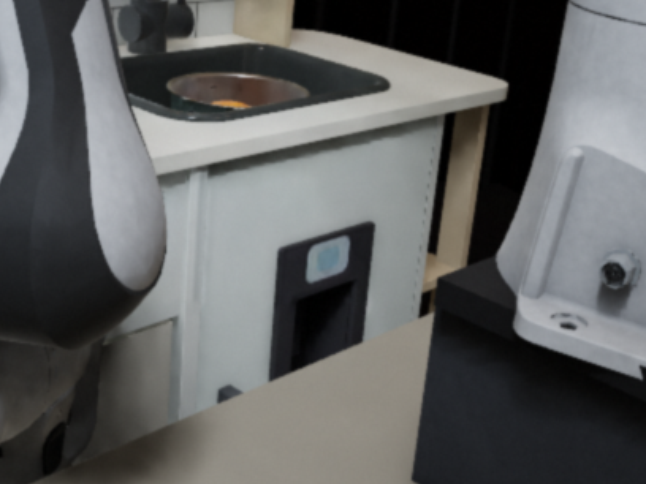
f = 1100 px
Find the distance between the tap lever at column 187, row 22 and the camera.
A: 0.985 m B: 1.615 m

A

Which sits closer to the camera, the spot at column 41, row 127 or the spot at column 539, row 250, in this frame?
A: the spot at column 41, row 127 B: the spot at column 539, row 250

A

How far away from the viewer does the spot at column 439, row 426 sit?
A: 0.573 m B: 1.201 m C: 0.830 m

A

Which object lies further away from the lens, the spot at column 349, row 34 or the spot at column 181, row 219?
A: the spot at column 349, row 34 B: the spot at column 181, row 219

A

